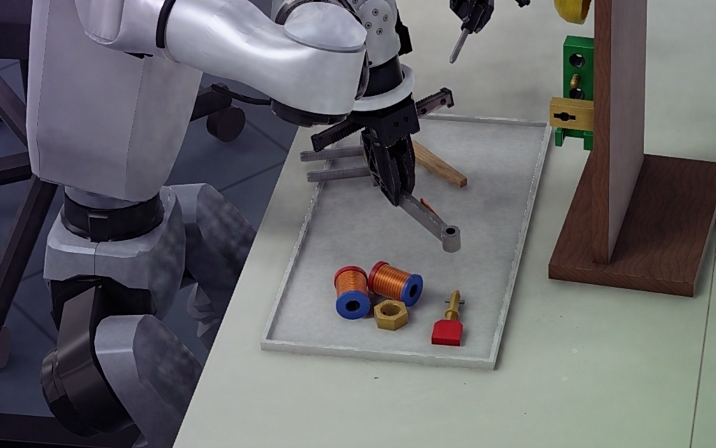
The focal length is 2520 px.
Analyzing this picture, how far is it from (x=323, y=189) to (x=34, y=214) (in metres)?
1.21

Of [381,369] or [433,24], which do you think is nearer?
[381,369]

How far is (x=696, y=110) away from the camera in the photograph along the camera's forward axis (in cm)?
236.7

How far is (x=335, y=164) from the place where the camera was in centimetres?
231.4

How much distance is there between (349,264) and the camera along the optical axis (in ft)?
7.18

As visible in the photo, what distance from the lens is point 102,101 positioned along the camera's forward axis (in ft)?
6.94

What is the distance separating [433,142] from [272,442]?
43.5 cm

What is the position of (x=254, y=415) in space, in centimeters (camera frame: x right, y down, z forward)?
(-8.3, 15.4, 203.6)

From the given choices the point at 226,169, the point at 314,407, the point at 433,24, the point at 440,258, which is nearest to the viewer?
the point at 314,407

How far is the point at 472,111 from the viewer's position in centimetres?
238.4

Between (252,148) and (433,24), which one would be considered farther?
(252,148)

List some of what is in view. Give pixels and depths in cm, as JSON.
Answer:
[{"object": "armature", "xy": [447, 235], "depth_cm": 209.6}, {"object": "magnet", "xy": [352, 151], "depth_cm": 230.9}, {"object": "wedge", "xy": [423, 152], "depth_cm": 230.8}, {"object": "coil", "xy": [350, 306], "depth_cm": 212.4}, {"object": "red block-handled pin", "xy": [449, 332], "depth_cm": 209.0}, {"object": "brown wooden board", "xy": [658, 206], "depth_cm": 221.6}]

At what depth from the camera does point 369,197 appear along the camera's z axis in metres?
2.27

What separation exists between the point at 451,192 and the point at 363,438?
1.113ft

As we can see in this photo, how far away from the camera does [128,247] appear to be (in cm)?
225.8

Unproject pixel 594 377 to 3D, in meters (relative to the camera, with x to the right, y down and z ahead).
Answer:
(0.193, 0.125, 2.054)

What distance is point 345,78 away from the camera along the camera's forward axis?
6.185 feet

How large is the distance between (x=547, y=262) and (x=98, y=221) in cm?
40.4
